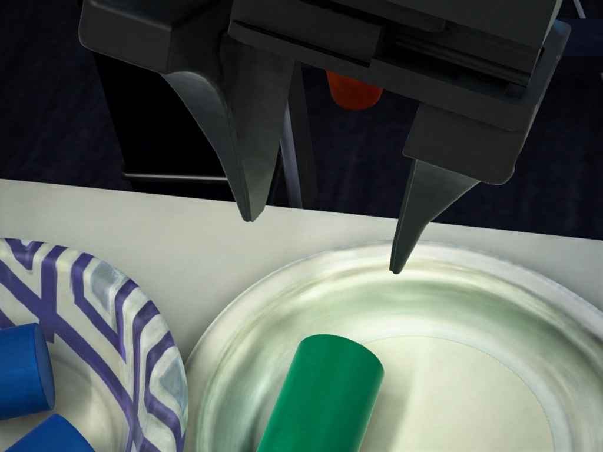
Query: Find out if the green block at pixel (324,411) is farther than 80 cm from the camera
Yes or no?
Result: no
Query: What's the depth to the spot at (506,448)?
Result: Depth: 40.1 cm.
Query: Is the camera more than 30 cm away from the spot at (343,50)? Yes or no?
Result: no
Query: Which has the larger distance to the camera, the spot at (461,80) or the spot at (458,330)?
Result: It would be the spot at (458,330).
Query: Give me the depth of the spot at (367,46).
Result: The depth is 24.2 cm.
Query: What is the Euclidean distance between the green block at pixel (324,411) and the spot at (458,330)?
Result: Close to 6.8 cm.
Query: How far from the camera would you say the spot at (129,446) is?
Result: The camera is 40.0 cm from the spot at (129,446).
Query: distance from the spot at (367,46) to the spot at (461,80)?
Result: Roughly 1.9 cm.
